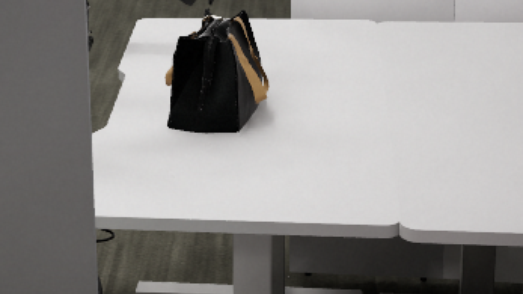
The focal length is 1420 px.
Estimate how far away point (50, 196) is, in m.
2.118
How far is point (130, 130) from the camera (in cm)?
293.1
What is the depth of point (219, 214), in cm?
252.9
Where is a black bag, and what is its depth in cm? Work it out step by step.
Position in the image: (213, 95)
Endpoints: (165, 72), (263, 68)
Span in pixels = √((263 - 165)² + (72 - 68)²) = 98 px
True span ≈ 20.8 cm
Depth = focal length · true span / span in pixels = 1420 · 20.8 / 98 = 301.4 cm
